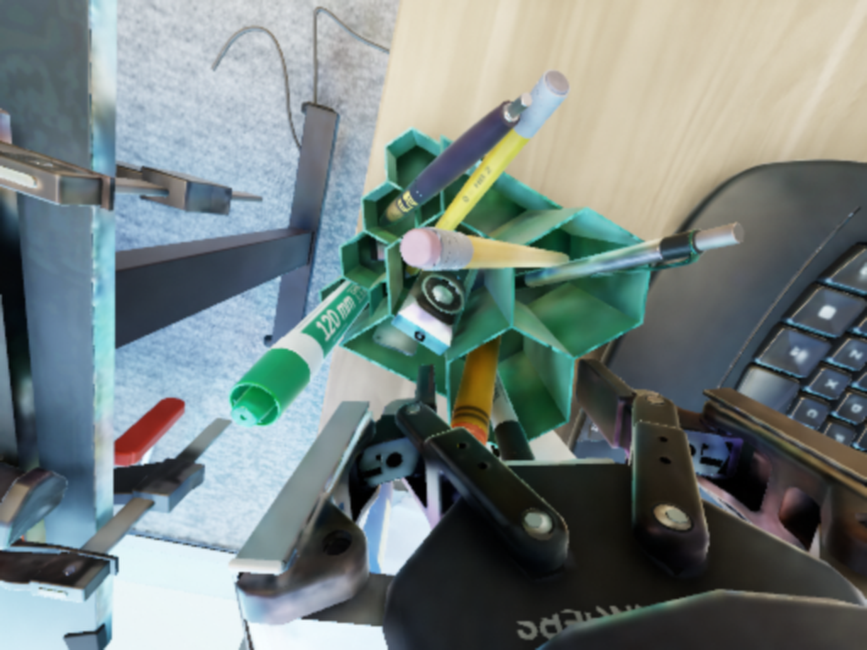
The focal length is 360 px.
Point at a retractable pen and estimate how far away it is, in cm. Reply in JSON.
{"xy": [701, 242], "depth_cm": 11.3}
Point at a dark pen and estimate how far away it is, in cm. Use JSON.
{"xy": [474, 136], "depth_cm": 10.1}
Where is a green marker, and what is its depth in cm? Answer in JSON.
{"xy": [325, 322], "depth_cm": 15.4}
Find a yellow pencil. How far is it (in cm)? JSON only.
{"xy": [463, 254], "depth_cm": 7.3}
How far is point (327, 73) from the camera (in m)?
0.83
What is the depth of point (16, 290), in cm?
21.6
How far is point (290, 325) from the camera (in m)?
0.93
